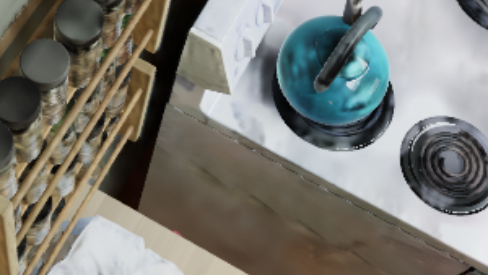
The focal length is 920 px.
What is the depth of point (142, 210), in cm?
216.0
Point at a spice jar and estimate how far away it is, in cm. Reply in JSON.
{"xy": [21, 109], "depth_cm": 77.8}
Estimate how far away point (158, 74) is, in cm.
202.1
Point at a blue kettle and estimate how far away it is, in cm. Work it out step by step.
Position in the image: (318, 93)
Endpoints: (308, 19), (375, 108)
Span in pixels = √((375 - 308)² + (108 - 19)²) = 111 px
Actual span ≈ 18.8 cm
Depth = focal length × actual span / span in pixels = 920 × 18.8 / 111 = 155.8 cm
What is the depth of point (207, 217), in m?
1.98
